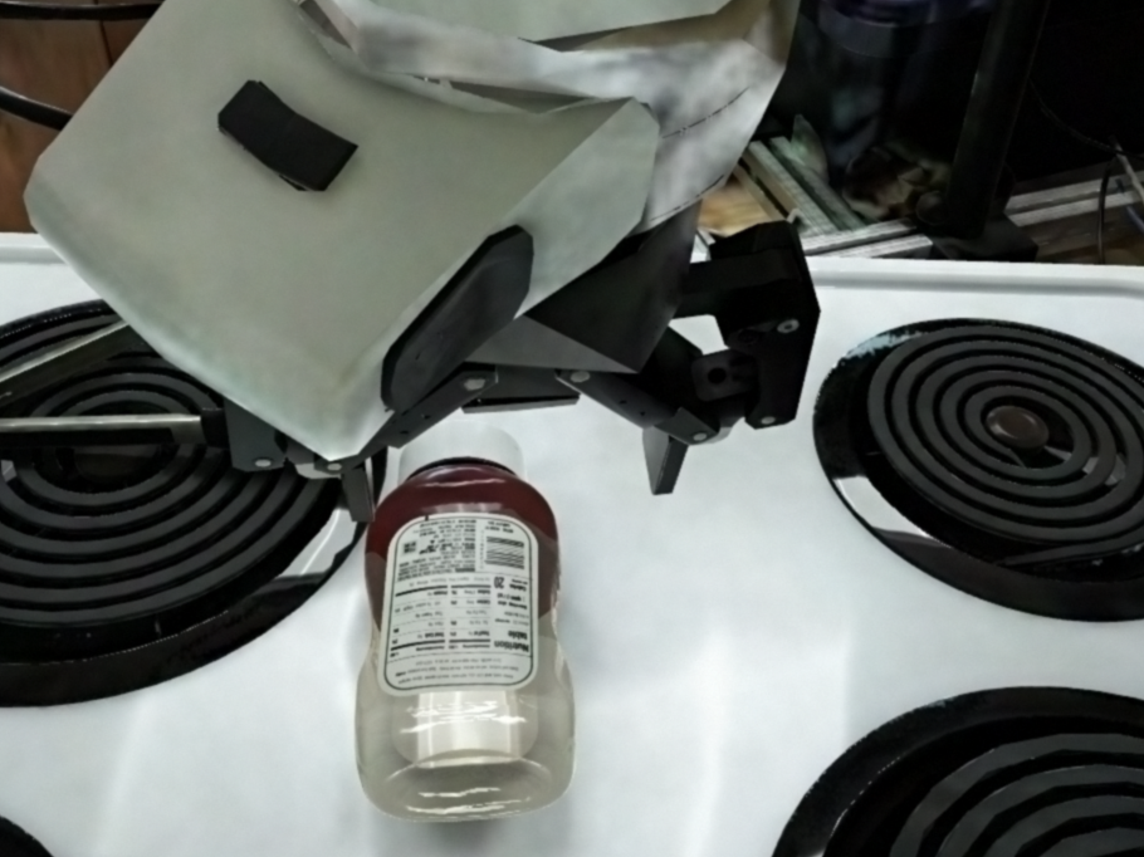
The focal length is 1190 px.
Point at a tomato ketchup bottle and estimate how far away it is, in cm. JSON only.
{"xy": [451, 720], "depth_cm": 37.3}
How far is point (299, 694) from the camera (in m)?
0.44
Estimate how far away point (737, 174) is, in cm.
102.3
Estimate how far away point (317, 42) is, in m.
0.17
